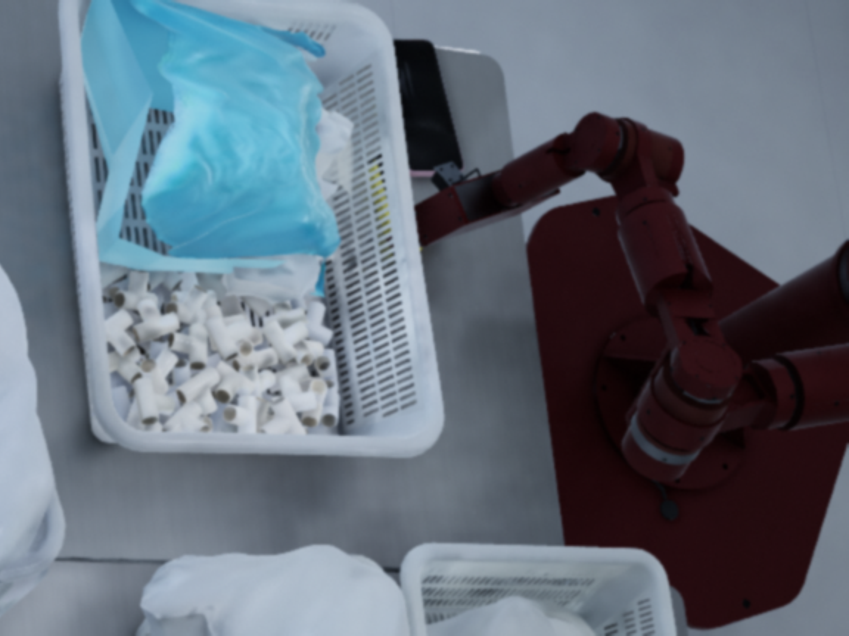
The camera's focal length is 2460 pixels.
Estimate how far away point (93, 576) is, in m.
2.359
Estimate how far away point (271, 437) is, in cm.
233.5
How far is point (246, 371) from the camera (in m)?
2.448
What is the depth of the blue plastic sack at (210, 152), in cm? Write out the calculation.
Real size ~ 26.3 cm
Edge pixels: (199, 9), (220, 273)
Size in the image = sqrt((220 - 199)**2 + (273 - 9)**2) = 265 px
Depth = focal length * real size / size in the image = 2460 * 26.3 / 265 = 244.1 cm
